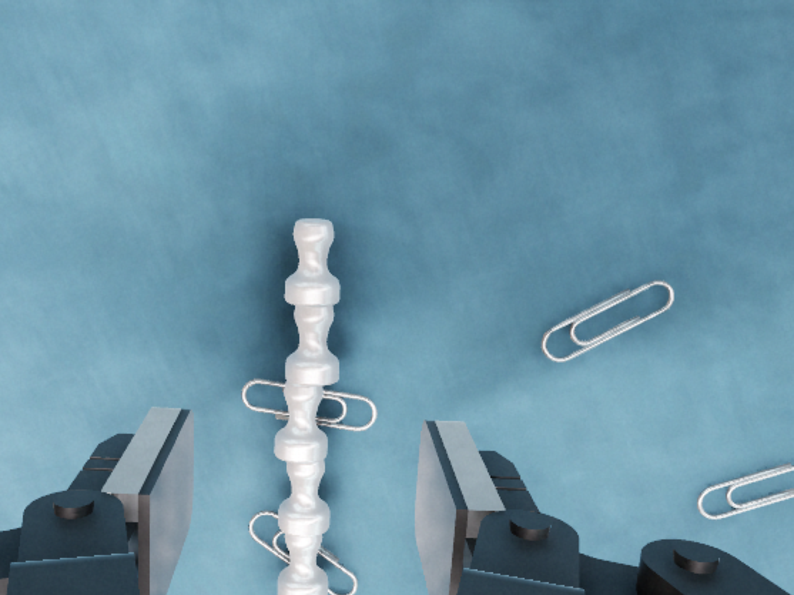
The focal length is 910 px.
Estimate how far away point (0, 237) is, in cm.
18.2
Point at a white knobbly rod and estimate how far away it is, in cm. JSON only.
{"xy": [304, 530], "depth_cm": 18.2}
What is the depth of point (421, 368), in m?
0.188
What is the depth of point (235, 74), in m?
0.175
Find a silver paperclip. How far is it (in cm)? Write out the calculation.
Position in the image: (575, 321)
Edges: (543, 351), (671, 287)
Size in pixels = √((671 - 543)² + (351 - 287)²) = 143 px
Real size ≈ 2.8 cm
Distance from the camera = focal length × real size / size in pixels = 910 × 2.8 / 143 = 17.8 cm
